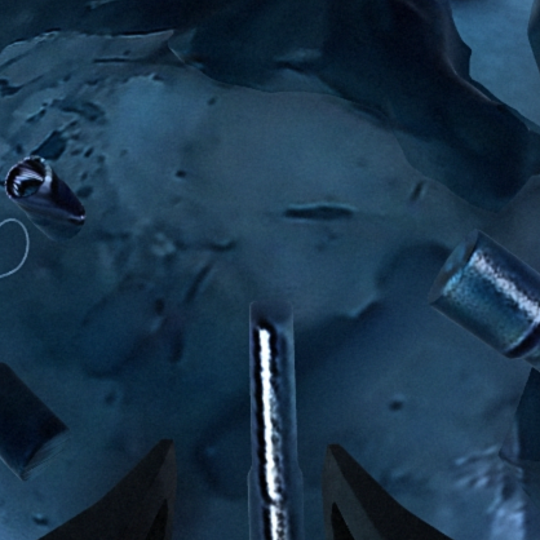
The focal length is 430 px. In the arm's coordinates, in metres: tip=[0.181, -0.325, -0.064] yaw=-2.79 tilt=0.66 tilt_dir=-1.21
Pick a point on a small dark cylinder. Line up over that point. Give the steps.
Small dark cylinder: at (36, 433)
Where the gripper would land: (249, 447)
Offset right in the picture ≈ -0.062 m
Offset up in the picture ≈ -0.001 m
Picture right, in the arm's axes = (cos(yaw), sin(yaw)) = (cos(-2.79), sin(-2.79)) = (-0.939, -0.344)
Picture up, in the arm's axes = (-sin(yaw), cos(yaw)) = (0.344, -0.939)
Move = offset right * picture right + offset up * picture up = -0.062 * (-0.939, -0.344) + (-0.001) * (0.344, -0.939) = (0.058, 0.022) m
Target = tip + move = (0.181, -0.325) + (0.058, 0.022) = (0.239, -0.303) m
Distance to move = sqrt(0.058^2 + 0.022^2) = 0.062 m
Lined up before the move (within 0.02 m)? 0.062 >= 0.02, so no
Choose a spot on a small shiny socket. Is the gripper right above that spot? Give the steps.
Small shiny socket: at (21, 185)
Where the gripper would land: (249, 447)
Offset right in the picture ≈ -0.079 m
Offset up in the picture ≈ 0.075 m
Picture right, in the arm's axes = (cos(yaw), sin(yaw)) = (cos(-2.79), sin(-2.79)) = (-0.939, -0.344)
Picture up, in the arm's axes = (-sin(yaw), cos(yaw)) = (0.344, -0.939)
Move = offset right * picture right + offset up * picture up = -0.079 * (-0.939, -0.344) + 0.075 * (0.344, -0.939) = (0.100, -0.043) m
Target = tip + move = (0.181, -0.325) + (0.100, -0.043) = (0.281, -0.368) m
Distance to move = sqrt(0.100^2 + (-0.043)^2) = 0.109 m
Lined up (within 0.02 m)? 0.109 >= 0.02, so no
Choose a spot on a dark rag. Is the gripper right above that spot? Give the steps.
Dark rag: at (286, 26)
Where the gripper would land: (249, 447)
Offset right in the picture ≈ 0.007 m
Offset up in the picture ≈ 0.154 m
Picture right, in the arm's axes = (cos(yaw), sin(yaw)) = (cos(-2.79), sin(-2.79)) = (-0.939, -0.344)
Picture up, in the arm's axes = (-sin(yaw), cos(yaw)) = (0.344, -0.939)
Move = offset right * picture right + offset up * picture up = 0.007 * (-0.939, -0.344) + 0.154 * (0.344, -0.939) = (0.046, -0.147) m
Target = tip + move = (0.181, -0.325) + (0.046, -0.147) = (0.227, -0.472) m
Distance to move = sqrt(0.046^2 + (-0.147)^2) = 0.154 m
Lined up (within 0.02 m)? 0.154 >= 0.02, so no
